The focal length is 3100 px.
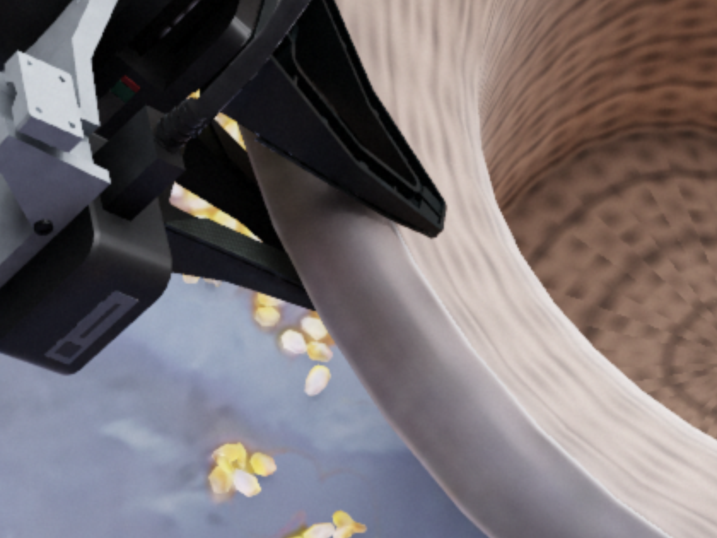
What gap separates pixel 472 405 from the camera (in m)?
0.73

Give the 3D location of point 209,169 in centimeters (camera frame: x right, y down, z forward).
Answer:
(-3.8, -2.5, 79.3)

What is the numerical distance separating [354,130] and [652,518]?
122mm

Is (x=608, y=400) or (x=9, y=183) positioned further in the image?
(x=608, y=400)

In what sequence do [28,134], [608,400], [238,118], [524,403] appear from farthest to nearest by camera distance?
1. [608,400]
2. [524,403]
3. [238,118]
4. [28,134]

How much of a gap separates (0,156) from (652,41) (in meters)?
0.63

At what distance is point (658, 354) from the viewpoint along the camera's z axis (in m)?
1.27

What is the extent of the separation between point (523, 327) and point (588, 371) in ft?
0.08

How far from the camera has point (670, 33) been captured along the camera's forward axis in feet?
4.09

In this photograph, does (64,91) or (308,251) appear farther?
(308,251)

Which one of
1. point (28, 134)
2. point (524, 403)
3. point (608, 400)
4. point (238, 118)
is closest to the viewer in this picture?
point (28, 134)

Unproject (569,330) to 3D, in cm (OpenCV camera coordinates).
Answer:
(6.1, 1.8, 90.3)

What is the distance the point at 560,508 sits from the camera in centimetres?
72.3

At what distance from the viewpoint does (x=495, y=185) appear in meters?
1.26

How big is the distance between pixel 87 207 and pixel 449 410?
0.359 feet

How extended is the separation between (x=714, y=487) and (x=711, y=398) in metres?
0.44

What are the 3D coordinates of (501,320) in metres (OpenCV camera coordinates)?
(0.039, 0.014, 0.845)

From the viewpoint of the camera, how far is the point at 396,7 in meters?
0.88

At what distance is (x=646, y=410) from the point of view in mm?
876

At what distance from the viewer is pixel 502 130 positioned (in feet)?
3.98

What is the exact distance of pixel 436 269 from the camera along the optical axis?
2.701 ft

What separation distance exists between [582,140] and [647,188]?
3.4cm

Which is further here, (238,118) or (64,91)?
(238,118)
